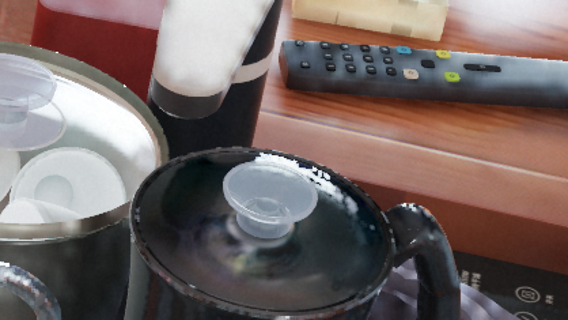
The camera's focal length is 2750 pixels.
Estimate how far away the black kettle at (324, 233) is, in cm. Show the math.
Actual size ≈ 14.2 cm
Edges: (132, 233), (444, 233)
Size in the image = 444 - 132 = 312 px
Depth = focal length × actual size / size in the image = 2750 × 14.2 / 312 = 125.2 cm
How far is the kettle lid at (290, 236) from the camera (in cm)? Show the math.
Actual size ≈ 10.9 cm
Edges: (140, 206), (384, 255)
Size in the image = √((384 - 140)² + (255 - 206)²) = 249 px
Depth = focal length × actual size / size in the image = 2750 × 10.9 / 249 = 120.4 cm
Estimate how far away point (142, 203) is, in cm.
120.2
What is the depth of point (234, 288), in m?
1.164
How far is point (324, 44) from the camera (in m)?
1.535
